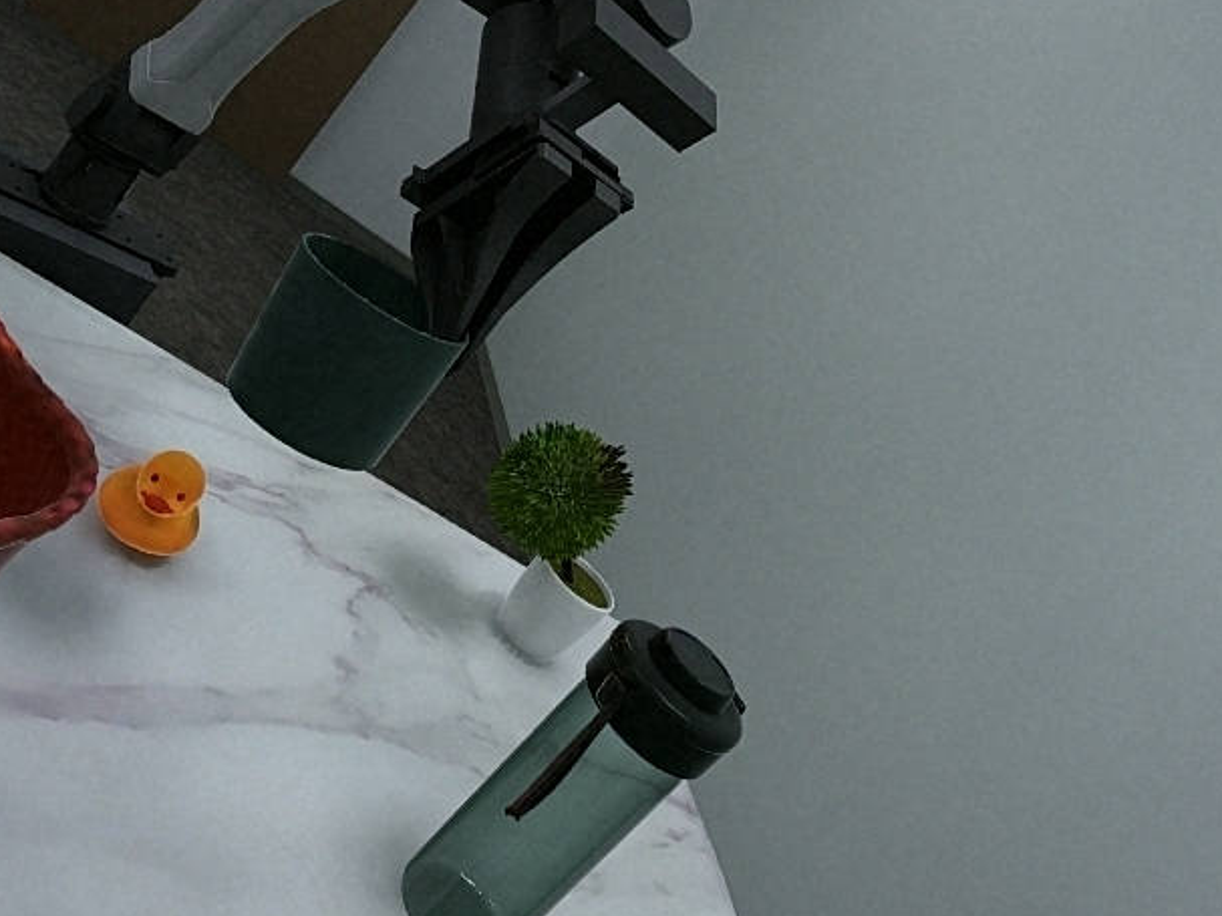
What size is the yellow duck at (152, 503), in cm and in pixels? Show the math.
Physical span ≈ 6.0 cm
Opposite edges: (96, 503), (199, 503)
Span in the image = 199 − 96 = 103 px
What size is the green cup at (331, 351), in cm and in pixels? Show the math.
Physical span ≈ 8.8 cm
Opposite edges: (263, 306), (418, 409)
Span in the image = √((418 − 263)² + (409 − 306)²) = 186 px
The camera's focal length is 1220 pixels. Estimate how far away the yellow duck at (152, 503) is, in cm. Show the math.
Distance from the camera = focal length × physical span / span in the image = 1220 × 6.0 / 103 = 71.1 cm
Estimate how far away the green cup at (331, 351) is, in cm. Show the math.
Distance from the camera = focal length × physical span / span in the image = 1220 × 8.8 / 186 = 57.7 cm
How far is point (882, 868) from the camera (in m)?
1.824
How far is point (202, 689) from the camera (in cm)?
69.1
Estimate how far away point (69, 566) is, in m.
0.693
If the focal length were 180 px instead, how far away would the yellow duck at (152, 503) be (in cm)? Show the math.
Distance from the camera = focal length × physical span / span in the image = 180 × 6.0 / 103 = 10.5 cm
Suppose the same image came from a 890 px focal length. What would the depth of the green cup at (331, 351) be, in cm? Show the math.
Distance from the camera = focal length × physical span / span in the image = 890 × 8.8 / 186 = 42.1 cm
